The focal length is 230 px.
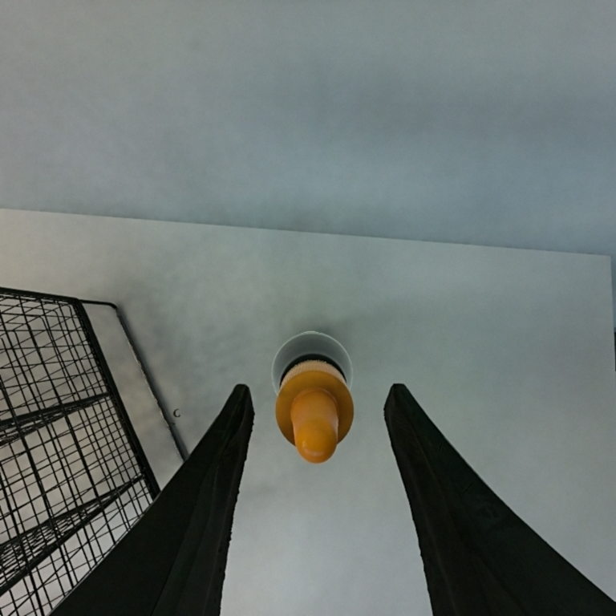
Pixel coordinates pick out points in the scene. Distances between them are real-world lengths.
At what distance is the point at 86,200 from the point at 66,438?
0.239 meters

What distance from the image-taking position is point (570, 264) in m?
0.248

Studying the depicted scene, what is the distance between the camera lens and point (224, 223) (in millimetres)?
249

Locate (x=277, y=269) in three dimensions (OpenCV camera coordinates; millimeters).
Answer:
(-32, -41, 249)

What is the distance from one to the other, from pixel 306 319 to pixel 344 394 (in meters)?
0.160

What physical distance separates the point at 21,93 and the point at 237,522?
13.69 inches

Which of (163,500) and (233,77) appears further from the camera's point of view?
(233,77)

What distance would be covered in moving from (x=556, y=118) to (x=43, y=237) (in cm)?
43.0

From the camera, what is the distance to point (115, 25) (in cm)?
8.6

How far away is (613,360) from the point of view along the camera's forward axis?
0.240m

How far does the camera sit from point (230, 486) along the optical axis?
0.077 metres

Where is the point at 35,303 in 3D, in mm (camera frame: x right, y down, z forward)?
(-291, -5, 246)

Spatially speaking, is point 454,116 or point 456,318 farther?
point 456,318

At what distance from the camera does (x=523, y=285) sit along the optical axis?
0.246 meters

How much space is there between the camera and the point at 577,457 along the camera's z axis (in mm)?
232

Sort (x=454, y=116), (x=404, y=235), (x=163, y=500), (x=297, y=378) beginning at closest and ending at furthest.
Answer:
1. (x=163, y=500)
2. (x=297, y=378)
3. (x=454, y=116)
4. (x=404, y=235)

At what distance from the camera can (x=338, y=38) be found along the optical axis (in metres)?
0.084
